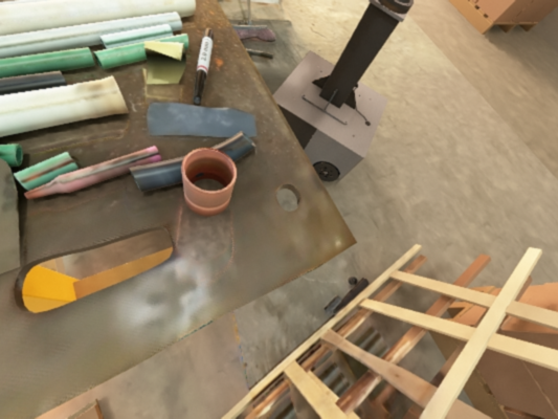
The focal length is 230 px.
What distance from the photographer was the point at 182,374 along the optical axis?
0.809m

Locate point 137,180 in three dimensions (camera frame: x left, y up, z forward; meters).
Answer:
(0.137, 0.028, 0.220)

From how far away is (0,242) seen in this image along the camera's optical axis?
183 mm

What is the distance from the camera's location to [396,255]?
127.2 cm

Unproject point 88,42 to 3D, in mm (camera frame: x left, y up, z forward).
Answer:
(240, 210, 282)

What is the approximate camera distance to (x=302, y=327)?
98.9 cm

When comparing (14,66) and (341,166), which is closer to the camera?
(14,66)

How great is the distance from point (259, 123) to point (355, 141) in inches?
34.78

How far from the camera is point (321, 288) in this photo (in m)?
1.080

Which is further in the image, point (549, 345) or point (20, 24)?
point (549, 345)

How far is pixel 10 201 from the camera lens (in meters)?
0.191

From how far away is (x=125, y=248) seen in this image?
2.976 ft

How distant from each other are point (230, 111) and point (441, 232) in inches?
60.34

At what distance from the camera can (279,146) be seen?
12.65 inches

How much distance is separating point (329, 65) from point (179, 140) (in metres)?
1.282

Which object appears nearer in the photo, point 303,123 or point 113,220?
point 113,220

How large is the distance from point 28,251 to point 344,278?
1.119 meters
